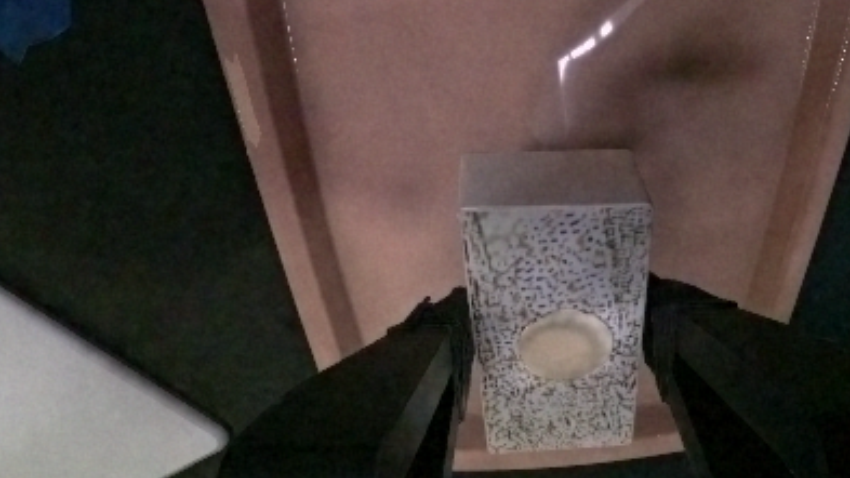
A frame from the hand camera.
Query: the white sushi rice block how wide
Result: 3.6 centimetres
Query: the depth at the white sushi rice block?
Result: 11.9 centimetres
